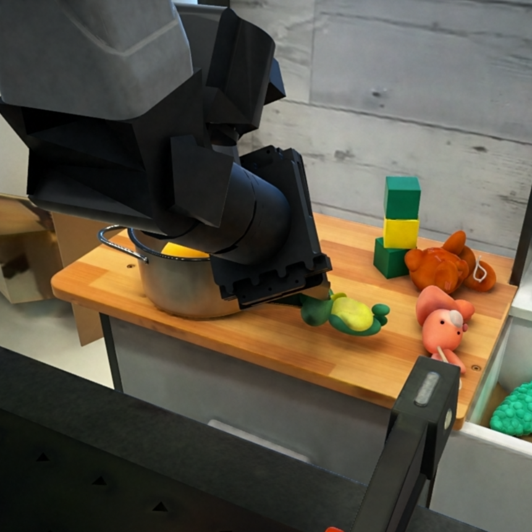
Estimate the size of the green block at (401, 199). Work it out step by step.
Actual span ≈ 4.0 cm
Opposite edges: (401, 219), (403, 176)
Span in pixels = √((403 - 401)² + (219 - 176)²) = 43 px
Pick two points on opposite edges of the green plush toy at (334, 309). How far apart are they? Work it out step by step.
Actual span ≈ 7.0 cm
Opposite edges: (301, 302), (387, 322)
Span in pixels = √((387 - 301)² + (322 - 302)²) = 88 px
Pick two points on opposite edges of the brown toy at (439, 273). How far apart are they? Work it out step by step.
Actual span ≈ 6.7 cm
Opposite edges: (414, 284), (480, 257)
Span in pixels = √((480 - 414)² + (284 - 257)²) = 71 px
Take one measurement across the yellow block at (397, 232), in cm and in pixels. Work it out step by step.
Actual span ≈ 3.3 cm
Opposite edges: (383, 232), (418, 232)
Span in pixels = 418 - 383 = 35 px
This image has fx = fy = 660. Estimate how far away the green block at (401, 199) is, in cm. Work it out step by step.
Distance = focal length × actual span / span in pixels = 660 × 4.0 / 43 = 61.4 cm
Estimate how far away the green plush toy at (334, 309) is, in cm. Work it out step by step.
Distance = focal length × actual span / span in pixels = 660 × 7.0 / 88 = 52.5 cm
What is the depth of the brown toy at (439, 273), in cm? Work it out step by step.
Distance = focal length × actual span / span in pixels = 660 × 6.7 / 71 = 62.3 cm
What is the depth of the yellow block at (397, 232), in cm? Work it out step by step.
Distance = focal length × actual span / span in pixels = 660 × 3.3 / 35 = 62.2 cm
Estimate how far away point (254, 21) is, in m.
0.653
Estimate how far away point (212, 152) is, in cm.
30.2
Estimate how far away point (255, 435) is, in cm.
59.9
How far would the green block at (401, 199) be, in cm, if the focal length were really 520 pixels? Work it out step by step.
Distance = focal length × actual span / span in pixels = 520 × 4.0 / 43 = 48.4 cm
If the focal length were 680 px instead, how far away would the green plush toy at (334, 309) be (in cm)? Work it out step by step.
Distance = focal length × actual span / span in pixels = 680 × 7.0 / 88 = 54.1 cm
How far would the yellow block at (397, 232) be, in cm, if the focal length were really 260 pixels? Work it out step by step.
Distance = focal length × actual span / span in pixels = 260 × 3.3 / 35 = 24.5 cm
